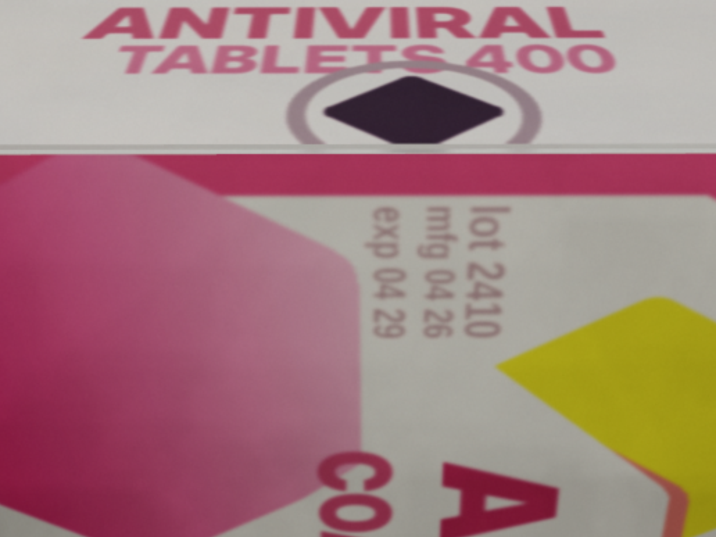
Q1. Where along the depth axis is pixel <256, 515>, counting from the camera, in centimeters? A rough figure will do. Answer in a sentence.
A1. Along the camera's viewing axis, pixel <256, 515> is 9 cm out.

Q2. Guess how far pixel <276, 224> is from the lens. Give it in centimeters. A rough figure will do. Answer in a sentence.
A2. Pixel <276, 224> is at a depth of 8 cm.

Q3. how far pixel <46, 315> from pixel <38, 40>
Give it in centimeters. A rough figure will do. Answer in a sentence.
A3. Pixel <46, 315> and pixel <38, 40> are 2 cm apart.

Q4. What distance is pixel <46, 315> from the camera at, in centimeters? A rough figure will do. Answer in a sentence.
A4. Seen from the camera, pixel <46, 315> lies at a depth of 8 cm.

Q5. Distance from pixel <662, 493> to pixel <371, 491>, in centimeters? A rough figure will do. Answer in a sentence.
A5. Pixel <371, 491> and pixel <662, 493> sit about 2 cm from each other.

